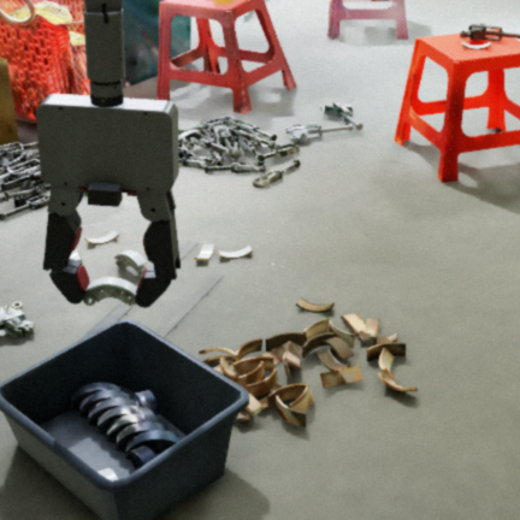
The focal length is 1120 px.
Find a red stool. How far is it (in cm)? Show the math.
Location: (273, 61)
Edges: (159, 48), (282, 52)
Apparent size = √((282 - 159)² + (52 - 48)²) = 123 px
Physical size ≈ 31.9 cm
Depth = focal length × physical size / apparent size = 1120 × 31.9 / 123 = 290.5 cm
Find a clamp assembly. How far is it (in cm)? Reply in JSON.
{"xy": [477, 29], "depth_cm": 244.9}
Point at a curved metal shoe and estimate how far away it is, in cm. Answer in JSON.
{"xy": [100, 291], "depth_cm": 156.9}
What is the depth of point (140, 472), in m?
1.352
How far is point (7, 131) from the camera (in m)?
2.607
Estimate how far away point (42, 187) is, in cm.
233.7
